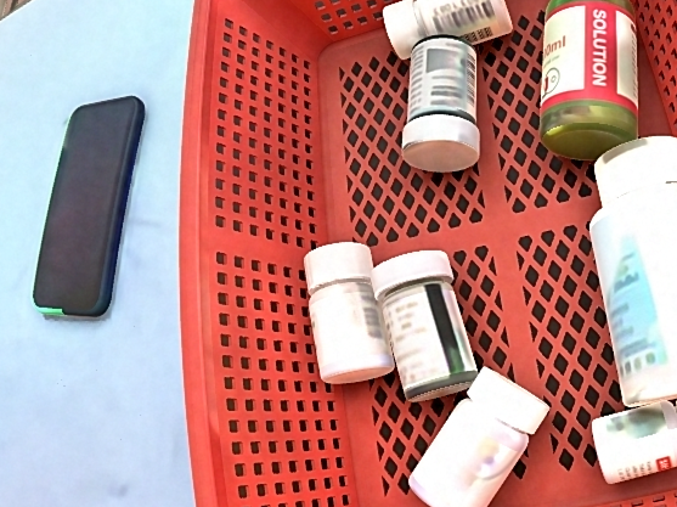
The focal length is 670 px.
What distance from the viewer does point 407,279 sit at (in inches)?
10.18

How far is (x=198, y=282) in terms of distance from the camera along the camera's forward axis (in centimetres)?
25.4

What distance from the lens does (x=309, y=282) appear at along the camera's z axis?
28.5 cm

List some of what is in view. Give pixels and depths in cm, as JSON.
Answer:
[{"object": "green bottle", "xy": [577, 94], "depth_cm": 23.9}, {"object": "large white bottle", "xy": [672, 230], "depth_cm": 20.2}, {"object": "black phone", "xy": [109, 139], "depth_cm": 43.3}]

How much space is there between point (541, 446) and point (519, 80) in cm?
16.7

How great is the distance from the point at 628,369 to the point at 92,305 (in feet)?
1.031

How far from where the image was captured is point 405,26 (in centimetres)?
29.4

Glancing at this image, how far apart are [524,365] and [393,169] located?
0.109 metres

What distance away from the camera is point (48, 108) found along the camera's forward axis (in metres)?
0.493

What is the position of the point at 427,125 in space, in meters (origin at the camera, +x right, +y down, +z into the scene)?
(0.036, -0.052, 0.271)

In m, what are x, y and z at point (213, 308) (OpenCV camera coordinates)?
(-0.048, 0.021, 0.256)

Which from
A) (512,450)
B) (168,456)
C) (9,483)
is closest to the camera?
(512,450)

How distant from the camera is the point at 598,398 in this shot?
0.252 metres

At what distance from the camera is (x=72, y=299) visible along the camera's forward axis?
0.410 metres

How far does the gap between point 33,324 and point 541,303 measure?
1.124 feet

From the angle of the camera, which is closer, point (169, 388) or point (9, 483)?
point (169, 388)

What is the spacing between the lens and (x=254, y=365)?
262mm
